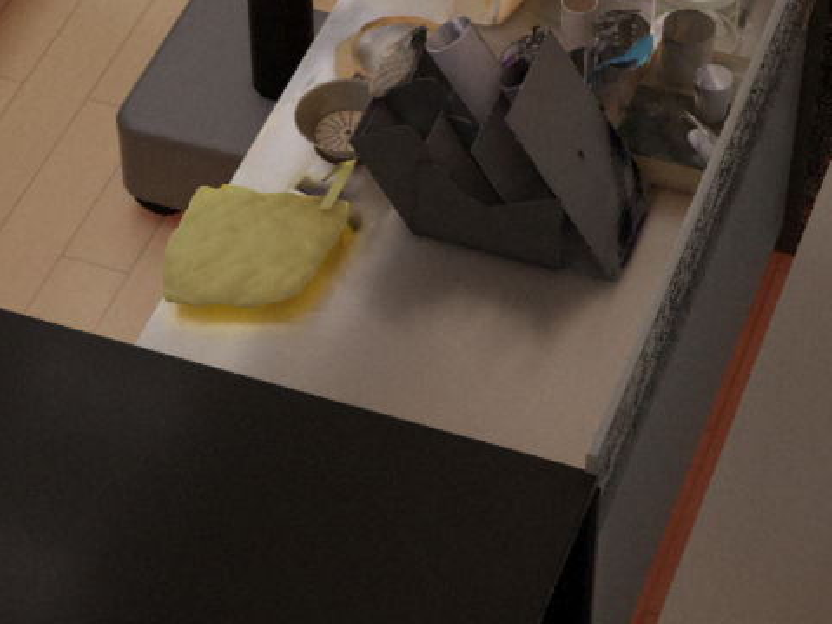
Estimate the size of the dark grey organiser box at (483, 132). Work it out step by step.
Physical size ≈ 46.3 cm
Opposite edges: (368, 103), (642, 173)
Size in the image = √((642 - 368)² + (173 - 103)²) = 283 px
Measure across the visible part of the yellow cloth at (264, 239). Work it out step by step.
Physical size ≈ 29.7 cm
Opposite edges: (163, 258), (343, 226)
Size in the image = √((343 - 163)² + (258 - 226)²) = 183 px
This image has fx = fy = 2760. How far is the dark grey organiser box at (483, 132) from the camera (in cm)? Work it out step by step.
Depth = focal length × physical size / size in the image = 2760 × 46.3 / 283 = 451.5 cm
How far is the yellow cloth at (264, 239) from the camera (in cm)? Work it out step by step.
Depth = focal length × physical size / size in the image = 2760 × 29.7 / 183 = 447.9 cm
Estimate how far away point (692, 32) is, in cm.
465.7
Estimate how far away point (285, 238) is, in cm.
440.8
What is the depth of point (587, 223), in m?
4.372
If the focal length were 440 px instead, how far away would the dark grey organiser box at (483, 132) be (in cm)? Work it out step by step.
Depth = focal length × physical size / size in the image = 440 × 46.3 / 283 = 72.0 cm
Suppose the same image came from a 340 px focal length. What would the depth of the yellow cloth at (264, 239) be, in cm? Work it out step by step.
Depth = focal length × physical size / size in the image = 340 × 29.7 / 183 = 55.2 cm
